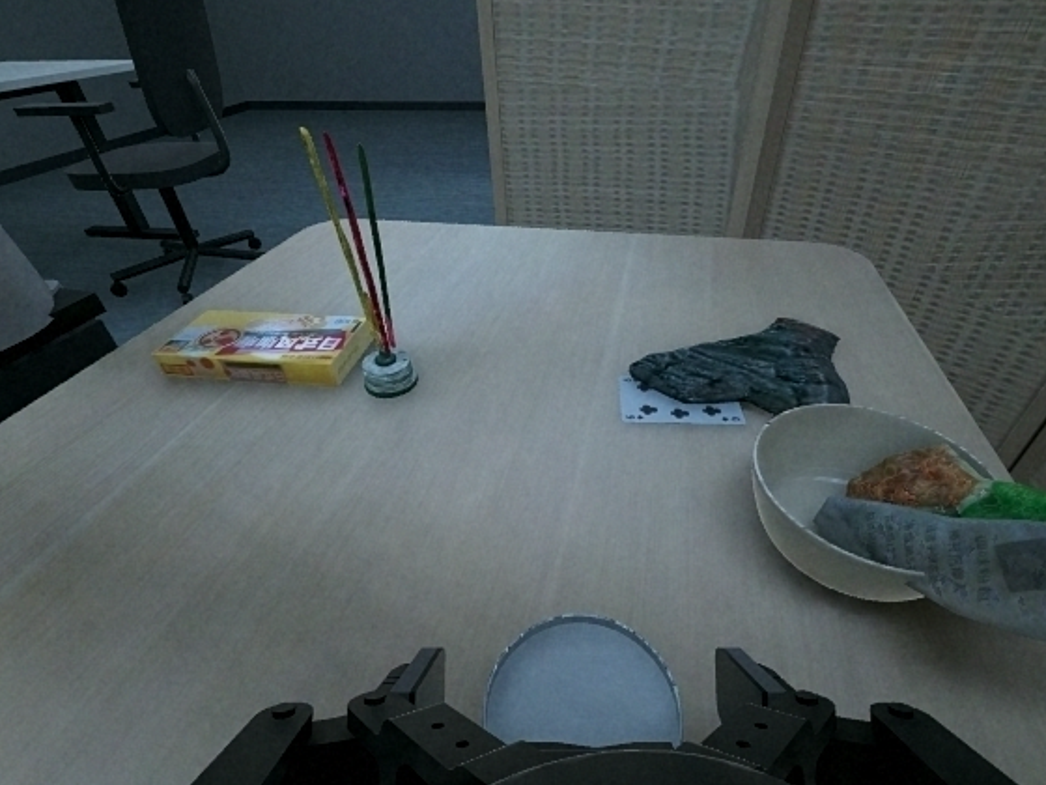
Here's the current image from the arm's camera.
[request] Find the distance between the playing card at 665,408 and the grey flat packet at 966,580. Give it in cm. Digits only.
[reply] 21.0
[request] Which object has the greater depth, the playing card or the grey flat packet?
[reply] playing card
[request] Depth reading at the dark crumpled cloth in cm? Digits only.
[reply] 39.9
[request] What is the real-world size of the yellow food box at its longest in cm? Digits only.
[reply] 16.0
